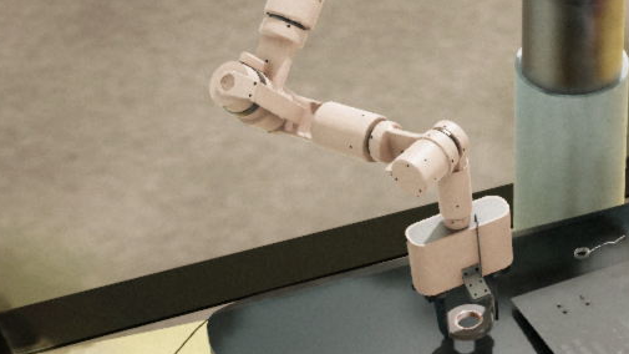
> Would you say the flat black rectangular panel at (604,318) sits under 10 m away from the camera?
yes
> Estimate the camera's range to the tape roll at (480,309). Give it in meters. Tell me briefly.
Maybe 4.43 m.
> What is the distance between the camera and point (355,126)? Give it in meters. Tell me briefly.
Depth: 4.24 m.
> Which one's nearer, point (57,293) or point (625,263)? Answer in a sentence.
Point (625,263) is nearer the lens.
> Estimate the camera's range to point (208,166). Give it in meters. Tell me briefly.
About 5.91 m.
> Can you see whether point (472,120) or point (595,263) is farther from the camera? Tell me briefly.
point (472,120)
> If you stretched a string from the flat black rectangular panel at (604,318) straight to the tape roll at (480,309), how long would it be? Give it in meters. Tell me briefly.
Around 0.18 m, point to point.
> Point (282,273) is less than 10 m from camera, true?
yes
